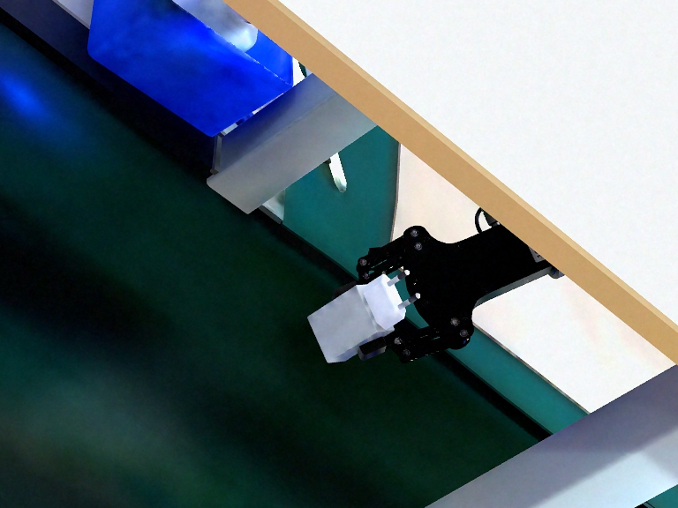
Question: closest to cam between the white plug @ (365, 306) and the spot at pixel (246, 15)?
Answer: spot at pixel (246, 15)

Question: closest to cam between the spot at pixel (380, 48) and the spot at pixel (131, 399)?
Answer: spot at pixel (380, 48)

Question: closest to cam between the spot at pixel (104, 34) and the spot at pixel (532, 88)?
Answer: spot at pixel (532, 88)

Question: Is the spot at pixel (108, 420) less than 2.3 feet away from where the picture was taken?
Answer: no

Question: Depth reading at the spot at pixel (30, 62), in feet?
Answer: 5.6

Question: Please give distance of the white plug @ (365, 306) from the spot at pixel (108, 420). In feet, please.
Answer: 0.8

